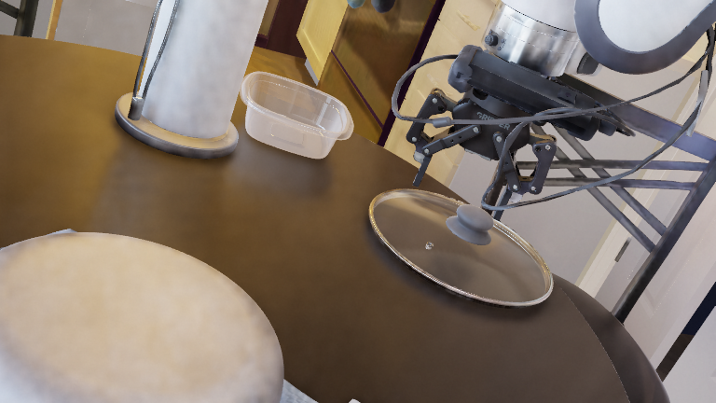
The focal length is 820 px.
> Find the distance between the paper towel holder at (x=126, y=109) and the spot at pixel (x=540, y=18).
(1) 102.3 centimeters
(2) 58.0 centimeters
2
> Which object has the greater depth, the clear plastic container at (x=288, y=104) or the paper towel holder at (x=126, y=109)?
(1) the paper towel holder
(2) the clear plastic container
2
> the depth at the glass lid at (x=450, y=229)?
(1) 222.1 centimeters
(2) 53.5 centimeters
(3) 109.1 centimeters
3
> Given 200 centimeters, is the spot at pixel (x=393, y=173) nearer the camera than that?
(1) No
(2) Yes
2
> From the camera's point of view, which is nearer: the spot at pixel (x=575, y=146) or the spot at pixel (x=198, y=85)?
(1) the spot at pixel (x=198, y=85)
(2) the spot at pixel (x=575, y=146)
1
